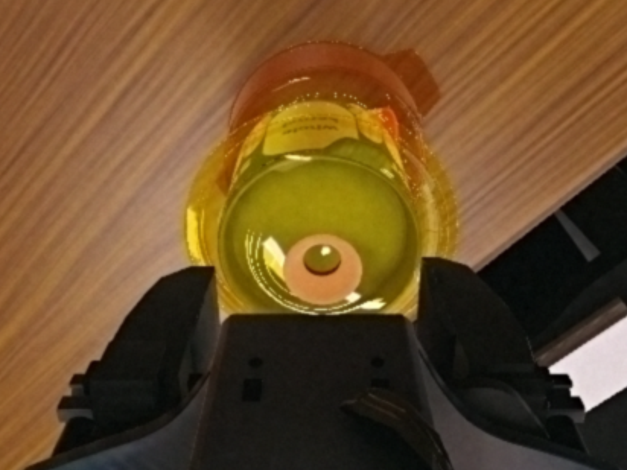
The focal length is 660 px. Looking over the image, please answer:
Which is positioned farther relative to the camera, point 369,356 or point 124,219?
point 124,219

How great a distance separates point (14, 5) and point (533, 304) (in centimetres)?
55.1

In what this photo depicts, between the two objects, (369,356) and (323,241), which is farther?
(323,241)

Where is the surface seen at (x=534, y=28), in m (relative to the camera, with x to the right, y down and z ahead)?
(0.090, -0.084, 0.270)

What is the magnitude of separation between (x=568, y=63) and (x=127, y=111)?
188 millimetres

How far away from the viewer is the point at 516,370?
121 millimetres

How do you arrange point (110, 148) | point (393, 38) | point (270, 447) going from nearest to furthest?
point (270, 447) < point (393, 38) < point (110, 148)

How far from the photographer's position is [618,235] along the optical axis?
0.94 meters

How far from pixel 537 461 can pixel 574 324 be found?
0.30 meters

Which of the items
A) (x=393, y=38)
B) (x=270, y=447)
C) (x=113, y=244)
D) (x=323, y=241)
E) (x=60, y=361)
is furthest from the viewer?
(x=60, y=361)

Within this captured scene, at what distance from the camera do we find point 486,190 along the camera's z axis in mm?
304

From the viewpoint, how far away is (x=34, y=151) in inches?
11.66

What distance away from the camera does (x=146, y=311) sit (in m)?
0.14

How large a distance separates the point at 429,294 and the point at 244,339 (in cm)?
6.3

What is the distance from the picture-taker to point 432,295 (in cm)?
14.3

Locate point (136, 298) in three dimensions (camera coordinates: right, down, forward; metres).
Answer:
(-0.089, 0.032, 0.332)

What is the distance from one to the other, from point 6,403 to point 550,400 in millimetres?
327

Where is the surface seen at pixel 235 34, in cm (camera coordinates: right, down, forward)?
(-3.2, -8.2, 27.2)

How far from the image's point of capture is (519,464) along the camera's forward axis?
107 millimetres

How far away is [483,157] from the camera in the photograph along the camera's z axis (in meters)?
0.30

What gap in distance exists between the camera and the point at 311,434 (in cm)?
7.6

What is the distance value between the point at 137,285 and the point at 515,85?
7.86 inches

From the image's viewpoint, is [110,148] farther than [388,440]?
Yes
